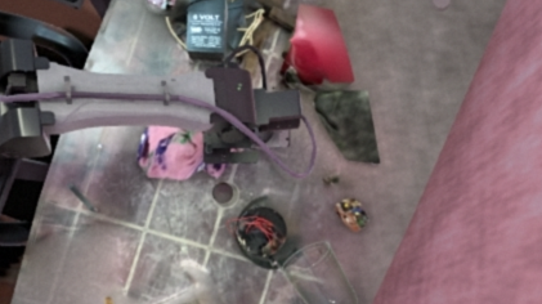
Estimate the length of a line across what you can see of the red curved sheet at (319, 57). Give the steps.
Real size ≈ 15.7 cm
Endpoints: (313, 92), (330, 9)
Size in pixels = sqrt((330 - 313)^2 + (92 - 9)^2) = 85 px
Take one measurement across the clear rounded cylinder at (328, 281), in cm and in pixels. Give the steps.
Real size ≈ 9.5 cm
Endpoints: (303, 300), (343, 271)
Size in pixels = sqrt((343 - 303)^2 + (300 - 271)^2) = 49 px
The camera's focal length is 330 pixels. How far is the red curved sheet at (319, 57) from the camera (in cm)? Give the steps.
Distance from the camera = focal length * real size / size in pixels = 330 * 15.7 / 85 = 61.0 cm
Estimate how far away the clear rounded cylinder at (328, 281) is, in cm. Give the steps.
Distance from the camera = focal length * real size / size in pixels = 330 * 9.5 / 49 = 64.0 cm
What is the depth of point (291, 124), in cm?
48.5
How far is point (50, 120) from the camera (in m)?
0.31
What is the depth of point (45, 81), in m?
0.31
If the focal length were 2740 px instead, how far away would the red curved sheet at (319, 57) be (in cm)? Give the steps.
Distance from the camera = focal length * real size / size in pixels = 2740 * 15.7 / 85 = 506.1 cm
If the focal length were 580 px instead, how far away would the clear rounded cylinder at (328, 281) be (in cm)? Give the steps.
Distance from the camera = focal length * real size / size in pixels = 580 * 9.5 / 49 = 112.4 cm
